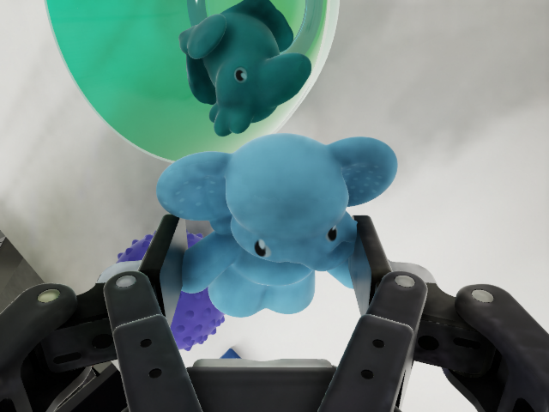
how far away is the dark teal toy located at 231,59 from the camera in this shot
A. 0.221 m B. 0.104 m C. 0.151 m
A

which of the light blue toy located at 272,240 and the spot at pixel 294,72 does the camera see from farther away
A. the light blue toy located at 272,240 B. the spot at pixel 294,72
B

Is the spot at pixel 401,364 farther from the camera than the spot at pixel 472,108, or is it the other way around?
A. the spot at pixel 472,108 B. the spot at pixel 401,364
A

In three-dimensional space, how far apart are the light blue toy located at 272,240 and the dark teal toy located at 231,59?
A. 0.066 m B. 0.114 m
B

